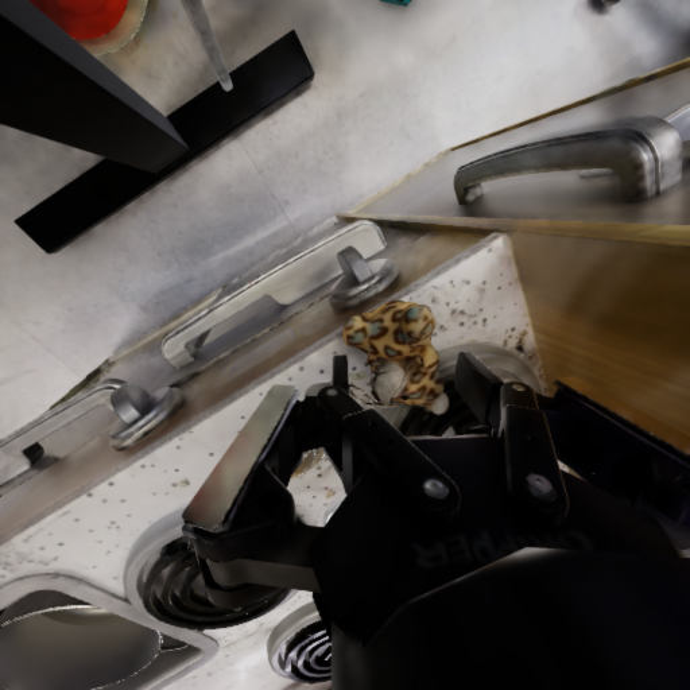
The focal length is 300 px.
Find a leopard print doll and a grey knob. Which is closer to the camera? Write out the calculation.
Leopard print doll: at (399, 328), depth ≈ 14.8 cm
Grey knob: at (134, 406), depth ≈ 20.6 cm
Depths: 14.8 < 20.6
Closer: leopard print doll
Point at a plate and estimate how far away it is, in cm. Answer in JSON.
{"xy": [126, 23], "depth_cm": 46.3}
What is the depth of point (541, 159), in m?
0.17
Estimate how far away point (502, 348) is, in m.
0.20
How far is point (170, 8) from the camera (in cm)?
49.8
